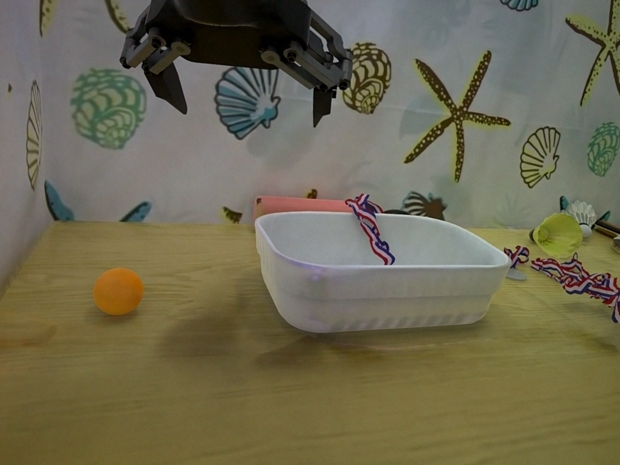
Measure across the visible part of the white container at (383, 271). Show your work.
True size ≈ 23.1 cm
Edge pixels: (261, 271), (507, 271)
Size in pixels = 507 - 261 = 246 px
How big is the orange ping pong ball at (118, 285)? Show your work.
True size ≈ 4.0 cm
Edge pixels: (118, 267), (118, 314)
Size in pixels = 314 - 267 = 47 px
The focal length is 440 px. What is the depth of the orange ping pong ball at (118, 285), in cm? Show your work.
Depth = focal length × true size / size in pixels = 440 × 4.0 / 47 = 37.4 cm
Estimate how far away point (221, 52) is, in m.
0.263
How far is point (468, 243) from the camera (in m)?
0.511
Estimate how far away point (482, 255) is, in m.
0.487
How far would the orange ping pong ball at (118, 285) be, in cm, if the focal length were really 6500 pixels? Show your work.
Depth = focal length × true size / size in pixels = 6500 × 4.0 / 47 = 553.2 cm
